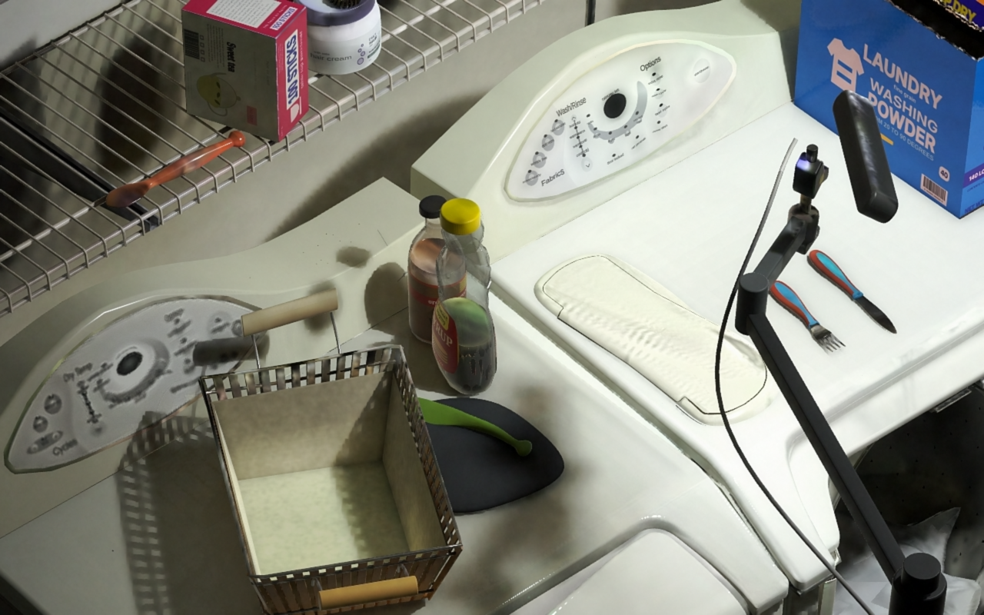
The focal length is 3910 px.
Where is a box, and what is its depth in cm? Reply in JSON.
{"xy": [260, 88], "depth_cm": 416.0}
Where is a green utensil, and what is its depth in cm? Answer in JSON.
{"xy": [439, 413], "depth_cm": 431.4}
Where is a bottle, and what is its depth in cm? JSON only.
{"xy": [468, 304], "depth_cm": 428.4}
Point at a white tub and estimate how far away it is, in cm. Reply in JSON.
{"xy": [359, 51], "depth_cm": 427.0}
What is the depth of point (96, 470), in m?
4.248
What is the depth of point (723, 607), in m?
4.219
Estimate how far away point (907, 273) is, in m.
4.524
